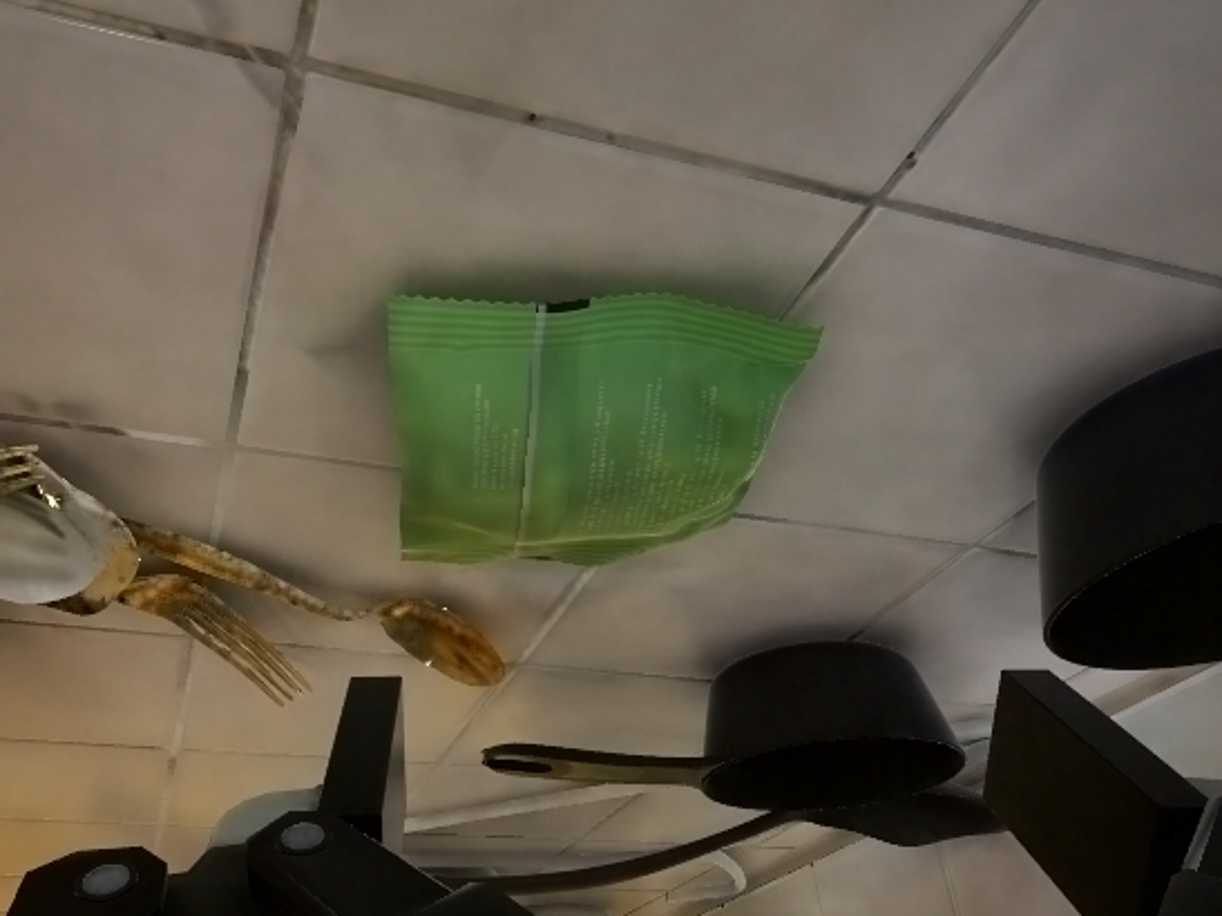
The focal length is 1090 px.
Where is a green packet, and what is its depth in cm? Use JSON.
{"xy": [680, 432], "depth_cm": 24.3}
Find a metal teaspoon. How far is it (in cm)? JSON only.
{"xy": [427, 622], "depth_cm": 35.2}
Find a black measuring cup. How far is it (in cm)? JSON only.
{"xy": [825, 720], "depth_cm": 35.9}
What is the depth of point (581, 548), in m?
0.29
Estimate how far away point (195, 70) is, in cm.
18.0
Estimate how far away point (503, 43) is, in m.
0.18
